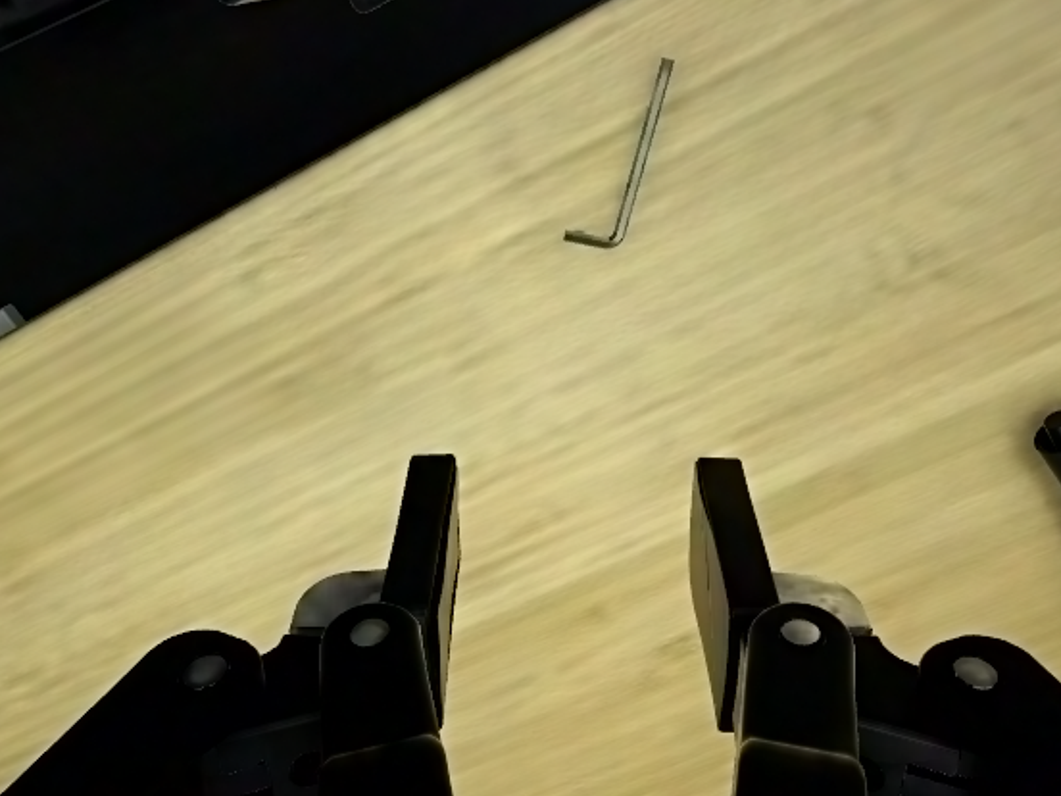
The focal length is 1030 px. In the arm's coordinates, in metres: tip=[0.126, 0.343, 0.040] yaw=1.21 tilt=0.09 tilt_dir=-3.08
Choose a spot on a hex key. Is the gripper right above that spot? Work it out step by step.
Hex key: pixel (589, 241)
Spot straight below the gripper: (582, 255)
Gap right in the picture ~ 0.002 m
Gap up in the picture ~ 0.006 m
Picture right, in the arm's axes = (cos(yaw), sin(yaw)) = (cos(1.21), sin(1.21)) = (0.353, 0.936)
Picture up, in the arm's axes = (-sin(yaw), cos(yaw)) = (-0.936, 0.353)
Move = gap right * picture right + gap up * picture up = 0.002 * (0.353, 0.936) + 0.006 * (-0.936, 0.353) = (-0.005, 0.004) m
Target = tip + move = (0.126, 0.343) + (-0.005, 0.004) = (0.121, 0.347) m
Length of the move = sqrt((-0.005)**2 + 0.004**2) = 0.006 m
Lined up (within 0.02 m)? 0.006 < 0.02, so yes
